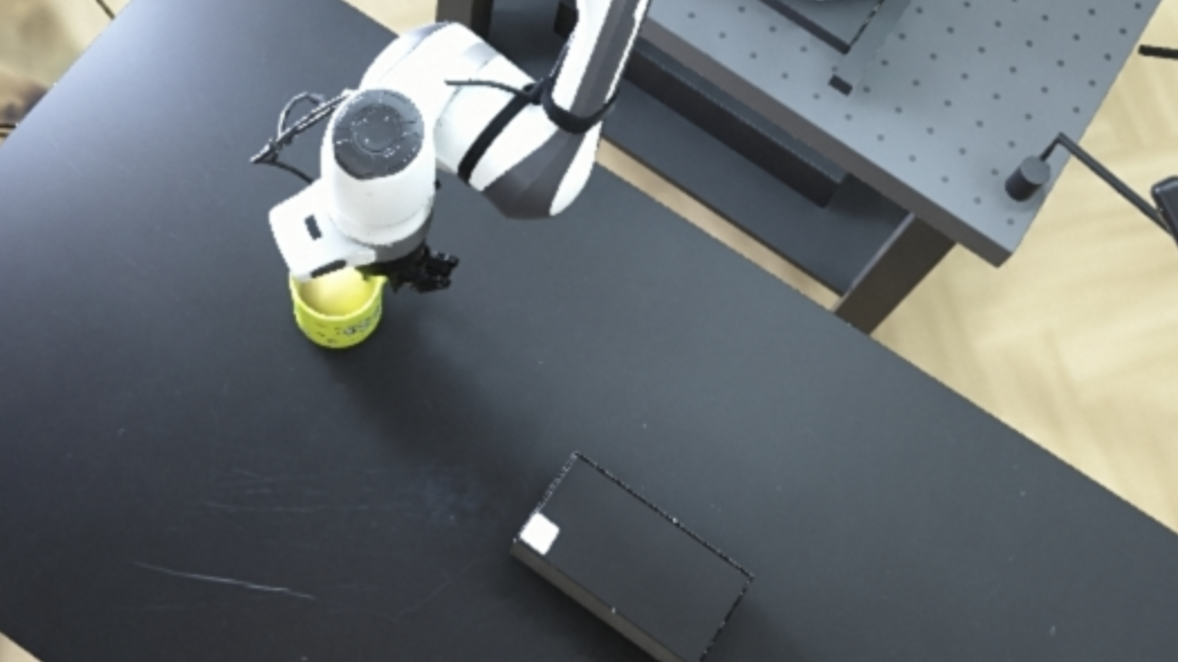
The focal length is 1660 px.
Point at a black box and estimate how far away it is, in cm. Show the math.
Pixel: (593, 559)
Edges: (542, 500), (722, 630)
Span in pixels = √((722 − 542)² + (630 − 500)²) = 222 px
Real span ≈ 19.8 cm
Distance from the camera = focal length × real span ÷ span in pixels = 1660 × 19.8 ÷ 222 = 148.1 cm
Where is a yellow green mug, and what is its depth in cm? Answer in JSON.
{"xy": [333, 335], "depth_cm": 158.7}
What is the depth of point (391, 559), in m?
1.550
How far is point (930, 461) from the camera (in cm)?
165.3
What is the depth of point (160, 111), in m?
1.708
